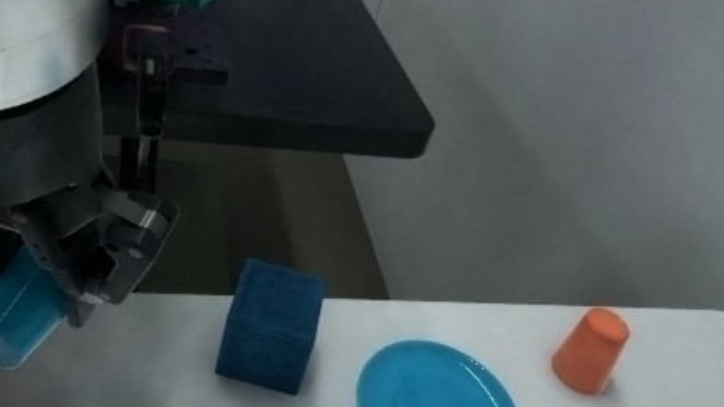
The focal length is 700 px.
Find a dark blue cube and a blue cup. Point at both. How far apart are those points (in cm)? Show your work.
Dark blue cube: at (259, 337), depth ≈ 42.4 cm
Blue cup: at (38, 294), depth ≈ 33.6 cm
Gap across the image ≈ 10.7 cm
Depth gap = 42.4 - 33.6 = 8.8 cm
Distance = √(gap across the image² + depth gap²) = √(10.7² + 8.8²) = 13.9 cm
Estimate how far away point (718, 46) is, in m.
0.71
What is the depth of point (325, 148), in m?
0.52
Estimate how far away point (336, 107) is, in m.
0.54
